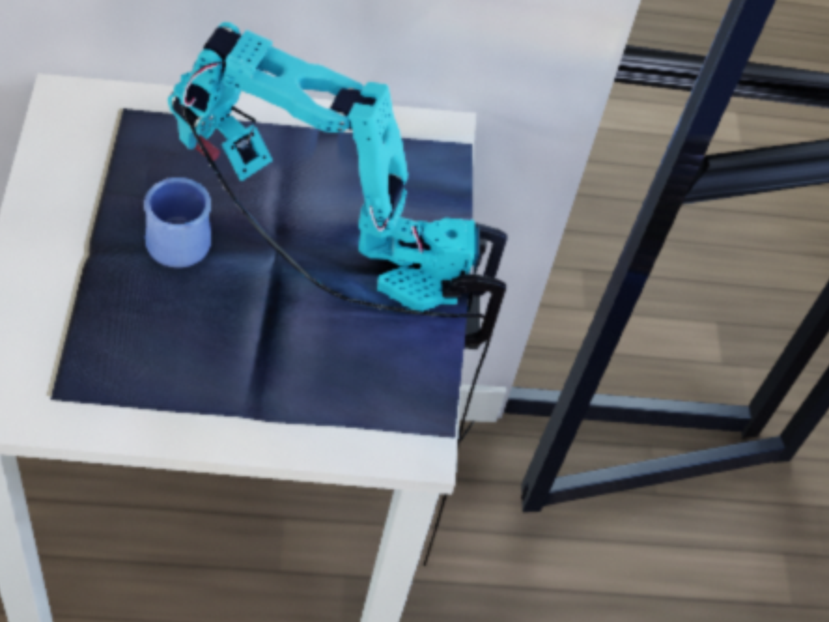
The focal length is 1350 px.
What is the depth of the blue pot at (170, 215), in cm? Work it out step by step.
Actual size: about 9.4 cm
Opposite edges: (177, 177), (177, 267)
Size in the image = 267 - 177 = 90 px
Distance = focal length * actual size / size in the image = 1350 * 9.4 / 90 = 141.0 cm
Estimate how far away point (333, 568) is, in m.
2.051
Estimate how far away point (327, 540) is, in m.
2.076
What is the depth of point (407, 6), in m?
1.509
